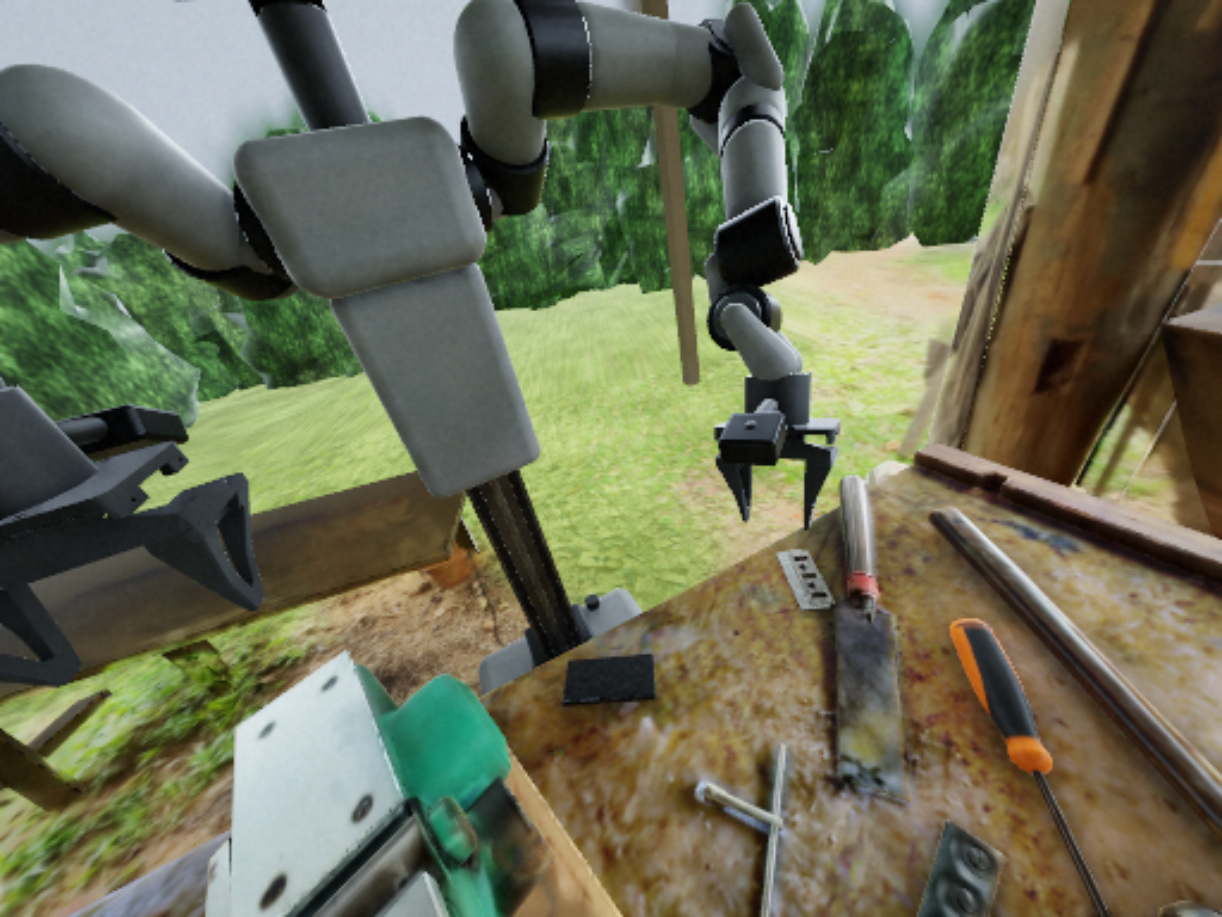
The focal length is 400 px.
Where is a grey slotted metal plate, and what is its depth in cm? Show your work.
Position in the image: (798, 588)
Endpoints: (792, 549), (818, 608)
Size in pixels = √((818 − 792)² + (608 − 549)²) = 64 px
Physical size ≈ 7.5 cm
Distance from the camera = focal length × physical size / size in pixels = 400 × 7.5 / 64 = 46.9 cm
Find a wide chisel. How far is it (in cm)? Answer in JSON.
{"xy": [867, 760], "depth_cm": 30.0}
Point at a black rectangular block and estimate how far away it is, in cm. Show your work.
Position in the image: (609, 686)
Endpoints: (565, 683), (653, 676)
Size in pixels = √((653 − 565)² + (683 − 676)²) = 88 px
Physical size ≈ 8.5 cm
Distance from the camera = focal length × physical size / size in pixels = 400 × 8.5 / 88 = 38.6 cm
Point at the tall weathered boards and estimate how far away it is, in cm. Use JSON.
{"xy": [953, 409], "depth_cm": 86.7}
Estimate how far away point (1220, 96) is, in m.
0.470
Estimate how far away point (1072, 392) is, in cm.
74.1
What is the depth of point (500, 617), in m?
1.470
